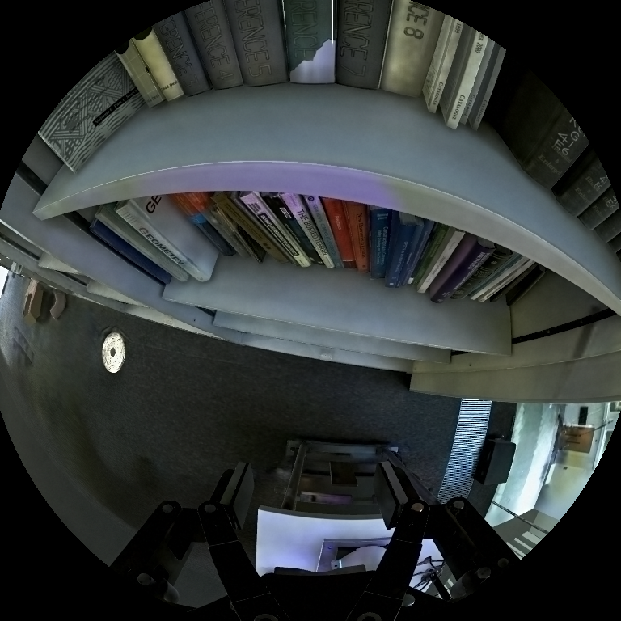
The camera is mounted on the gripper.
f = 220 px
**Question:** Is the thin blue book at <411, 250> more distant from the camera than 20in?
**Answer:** No

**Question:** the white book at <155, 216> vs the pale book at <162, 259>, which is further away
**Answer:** The pale book

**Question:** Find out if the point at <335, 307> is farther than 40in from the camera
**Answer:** No

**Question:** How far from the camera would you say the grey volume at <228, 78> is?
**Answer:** 4.7in

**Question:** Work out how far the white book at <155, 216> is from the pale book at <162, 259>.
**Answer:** 5.1in

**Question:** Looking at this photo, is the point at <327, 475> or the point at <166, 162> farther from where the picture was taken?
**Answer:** The point at <327, 475>

